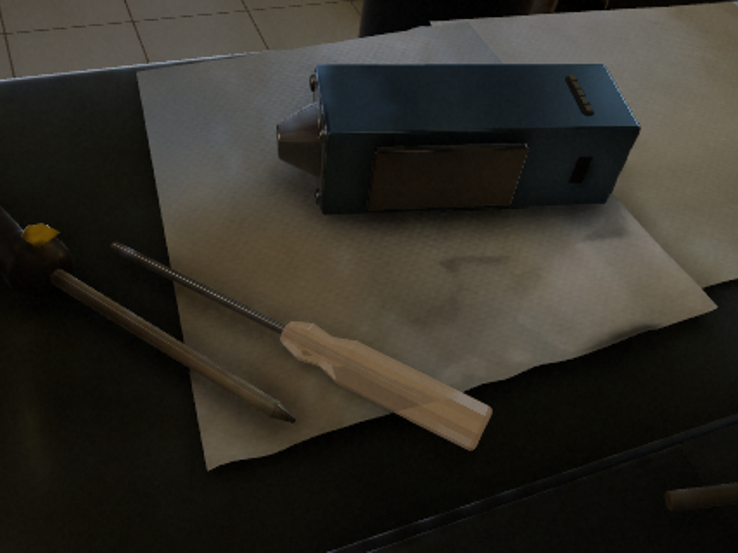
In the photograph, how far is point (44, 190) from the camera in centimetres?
30.5

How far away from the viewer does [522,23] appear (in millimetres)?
427

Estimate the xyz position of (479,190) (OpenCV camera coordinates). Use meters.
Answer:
(0.044, -0.034, 0.305)

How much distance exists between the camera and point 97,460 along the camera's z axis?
23.6 centimetres

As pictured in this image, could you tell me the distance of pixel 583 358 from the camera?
0.931 ft

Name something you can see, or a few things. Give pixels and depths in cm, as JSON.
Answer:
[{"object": "black yellow handled screwdriver", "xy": [33, 268], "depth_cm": 25.5}, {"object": "blue box", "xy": [417, 154], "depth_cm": 28.5}, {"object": "thin screwdriver", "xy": [358, 367], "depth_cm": 25.0}]

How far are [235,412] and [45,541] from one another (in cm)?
6.4

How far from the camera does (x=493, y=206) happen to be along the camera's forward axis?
0.319 m

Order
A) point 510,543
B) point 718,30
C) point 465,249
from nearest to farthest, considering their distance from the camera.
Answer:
1. point 510,543
2. point 465,249
3. point 718,30

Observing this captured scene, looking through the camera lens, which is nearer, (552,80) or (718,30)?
(552,80)

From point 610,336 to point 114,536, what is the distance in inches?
7.05

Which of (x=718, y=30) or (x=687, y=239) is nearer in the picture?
(x=687, y=239)

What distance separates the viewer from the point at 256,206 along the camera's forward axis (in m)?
0.311

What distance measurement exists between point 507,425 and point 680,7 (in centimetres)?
32.7

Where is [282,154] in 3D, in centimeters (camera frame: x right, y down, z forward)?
(-3.3, -4.7, 29.9)

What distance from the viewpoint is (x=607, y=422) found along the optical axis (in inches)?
10.51

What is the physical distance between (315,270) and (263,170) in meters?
0.058

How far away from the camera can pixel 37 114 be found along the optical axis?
33.2cm
